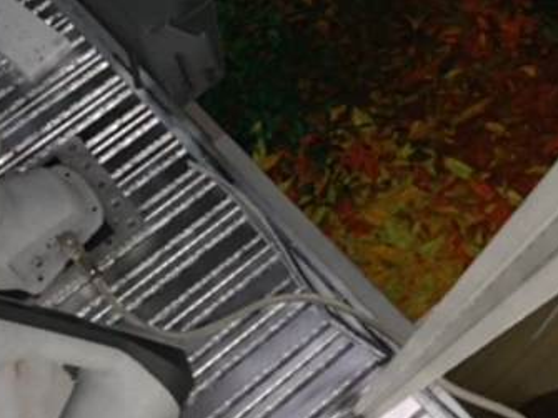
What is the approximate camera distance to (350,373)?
2.823 feet

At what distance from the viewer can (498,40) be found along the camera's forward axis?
1.184m

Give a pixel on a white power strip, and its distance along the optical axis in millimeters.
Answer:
[4, 35], 1075 millimeters

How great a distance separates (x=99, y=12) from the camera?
1.117m

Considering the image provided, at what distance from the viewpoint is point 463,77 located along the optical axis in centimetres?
116.0

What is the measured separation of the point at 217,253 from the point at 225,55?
0.453m

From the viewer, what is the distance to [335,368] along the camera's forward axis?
863 millimetres

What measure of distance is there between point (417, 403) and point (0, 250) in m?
0.595

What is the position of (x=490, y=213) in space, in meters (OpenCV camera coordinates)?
(0.331, 0.008, 1.051)

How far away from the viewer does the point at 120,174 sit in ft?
3.289

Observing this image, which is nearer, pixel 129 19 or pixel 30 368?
pixel 30 368

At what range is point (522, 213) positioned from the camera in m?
0.220

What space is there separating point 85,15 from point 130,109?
0.778 ft

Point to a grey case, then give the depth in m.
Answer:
[147,17], 0.973 m

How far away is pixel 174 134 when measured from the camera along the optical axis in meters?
1.018

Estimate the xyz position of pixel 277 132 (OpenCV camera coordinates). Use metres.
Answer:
(-0.010, -0.139, 1.119)

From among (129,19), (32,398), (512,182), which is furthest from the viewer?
(512,182)

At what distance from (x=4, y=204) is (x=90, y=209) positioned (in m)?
0.165

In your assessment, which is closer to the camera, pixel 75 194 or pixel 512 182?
pixel 75 194
